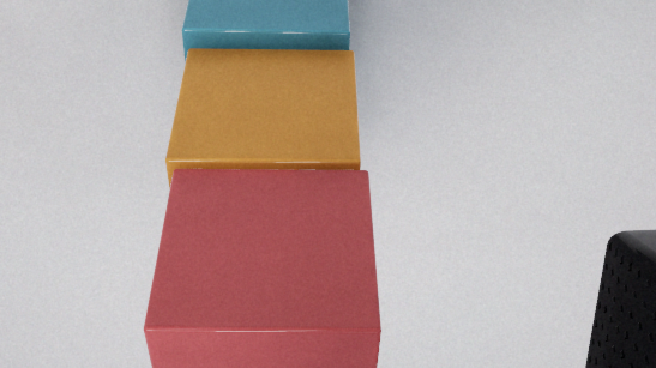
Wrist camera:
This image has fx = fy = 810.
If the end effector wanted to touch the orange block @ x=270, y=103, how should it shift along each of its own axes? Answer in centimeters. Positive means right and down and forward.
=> 0.1, 1.5, 10.2
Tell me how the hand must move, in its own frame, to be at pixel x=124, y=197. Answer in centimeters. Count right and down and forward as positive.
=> -5.5, 8.4, 19.0
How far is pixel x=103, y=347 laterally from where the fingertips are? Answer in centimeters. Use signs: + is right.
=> -7.7
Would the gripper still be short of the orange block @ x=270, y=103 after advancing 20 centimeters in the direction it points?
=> no
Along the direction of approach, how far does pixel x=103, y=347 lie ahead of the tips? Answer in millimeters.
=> 218
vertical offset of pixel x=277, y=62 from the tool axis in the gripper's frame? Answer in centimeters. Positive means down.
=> 1.0
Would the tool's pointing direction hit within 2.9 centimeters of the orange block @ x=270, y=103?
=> yes
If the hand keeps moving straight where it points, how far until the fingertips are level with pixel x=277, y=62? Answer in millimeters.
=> 116
